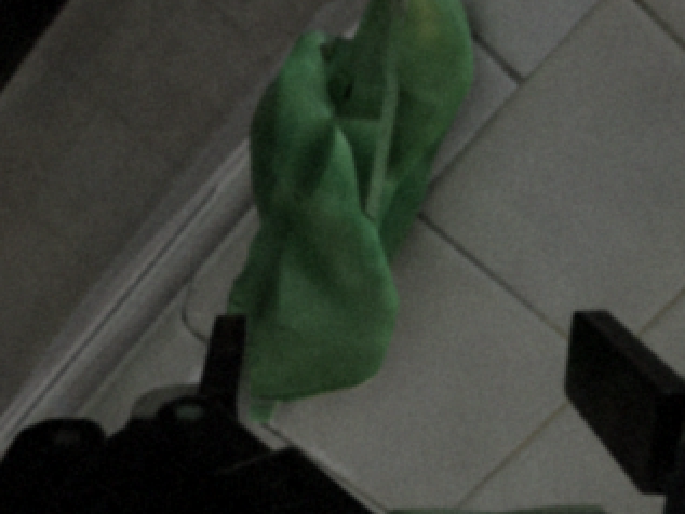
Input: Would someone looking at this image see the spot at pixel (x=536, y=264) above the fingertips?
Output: yes
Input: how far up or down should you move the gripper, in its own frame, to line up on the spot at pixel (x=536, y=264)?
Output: down: 0.028 meters
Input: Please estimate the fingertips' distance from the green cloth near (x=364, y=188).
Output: 0.074 meters
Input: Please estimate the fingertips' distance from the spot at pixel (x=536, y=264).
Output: 0.145 meters
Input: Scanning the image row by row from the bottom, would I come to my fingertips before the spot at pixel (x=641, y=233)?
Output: yes
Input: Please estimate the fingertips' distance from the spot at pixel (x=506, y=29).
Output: 0.146 meters
